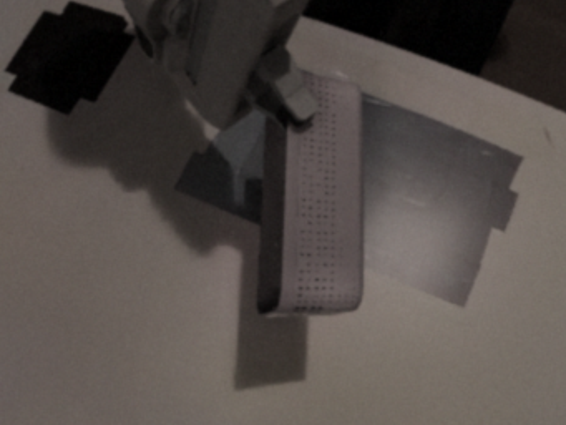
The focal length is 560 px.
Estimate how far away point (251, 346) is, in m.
0.483
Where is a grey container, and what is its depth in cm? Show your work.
Position in the image: (334, 133)
Endpoints: (310, 73), (310, 315)
Size in pixels = 315 - 73 = 242 px
Actual size ≈ 16.3 cm
Depth = focal length · actual size / size in pixels = 560 · 16.3 / 242 = 37.7 cm
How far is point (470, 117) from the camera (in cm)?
54.7
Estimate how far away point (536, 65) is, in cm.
139.1
